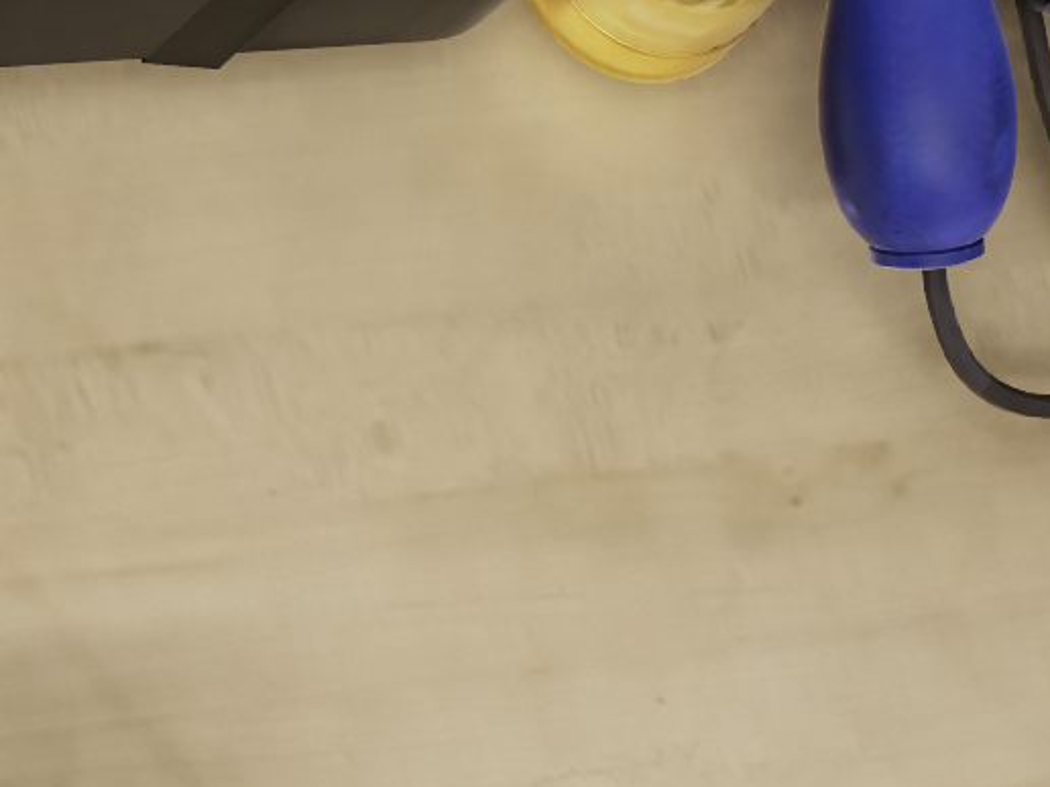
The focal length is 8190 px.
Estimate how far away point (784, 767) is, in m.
2.01
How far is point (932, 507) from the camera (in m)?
2.06
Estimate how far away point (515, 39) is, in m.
2.04
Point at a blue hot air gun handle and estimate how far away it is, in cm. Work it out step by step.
Pixel: (888, 149)
Edges: (818, 69), (1011, 69)
Span in the image = 1011 - 818 = 193 px
Actual span ≈ 4.7 cm
Distance = focal length × actual span / span in the image = 8190 × 4.7 / 193 = 199.4 cm
